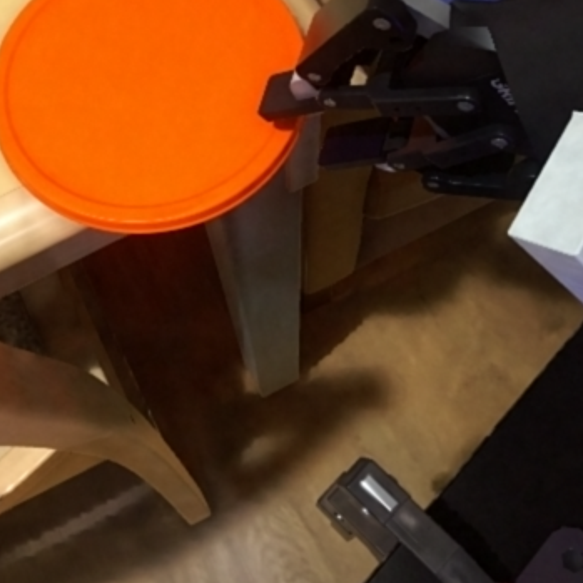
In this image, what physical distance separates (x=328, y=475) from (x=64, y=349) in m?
0.52

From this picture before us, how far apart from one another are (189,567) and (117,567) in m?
0.09

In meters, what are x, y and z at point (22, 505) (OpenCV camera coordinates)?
(-0.350, 0.278, 1.111)

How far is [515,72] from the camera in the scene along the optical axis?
28.2 centimetres

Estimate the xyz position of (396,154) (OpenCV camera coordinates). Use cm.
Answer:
(4.5, -6.0, 37.3)

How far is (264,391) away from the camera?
111.7cm

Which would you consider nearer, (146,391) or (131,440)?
(131,440)

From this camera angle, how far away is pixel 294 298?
2.609 ft

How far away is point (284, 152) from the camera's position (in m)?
0.40

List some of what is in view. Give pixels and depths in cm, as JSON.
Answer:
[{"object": "orange lid", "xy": [102, 132], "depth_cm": 39.6}]

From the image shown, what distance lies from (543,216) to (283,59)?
0.725 feet

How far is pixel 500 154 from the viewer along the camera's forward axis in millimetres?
384

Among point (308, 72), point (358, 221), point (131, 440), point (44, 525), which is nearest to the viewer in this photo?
point (308, 72)

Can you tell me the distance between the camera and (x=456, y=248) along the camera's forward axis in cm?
121.4

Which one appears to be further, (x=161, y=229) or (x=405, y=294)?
(x=405, y=294)

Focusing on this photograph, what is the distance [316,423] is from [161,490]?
28.3 centimetres

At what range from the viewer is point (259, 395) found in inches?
45.40

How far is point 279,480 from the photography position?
1120mm
